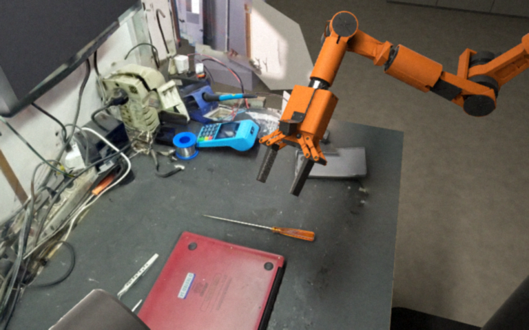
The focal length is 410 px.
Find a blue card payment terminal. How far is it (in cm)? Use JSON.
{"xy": [244, 139], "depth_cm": 101.2}
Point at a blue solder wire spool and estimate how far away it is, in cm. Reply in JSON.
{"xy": [187, 152], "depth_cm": 104.3}
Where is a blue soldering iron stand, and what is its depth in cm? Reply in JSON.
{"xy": [199, 109], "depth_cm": 114.1}
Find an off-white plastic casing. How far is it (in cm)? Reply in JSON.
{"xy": [173, 93], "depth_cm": 110.9}
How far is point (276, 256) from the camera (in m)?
0.824
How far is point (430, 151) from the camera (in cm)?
215.0
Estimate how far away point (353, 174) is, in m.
0.992
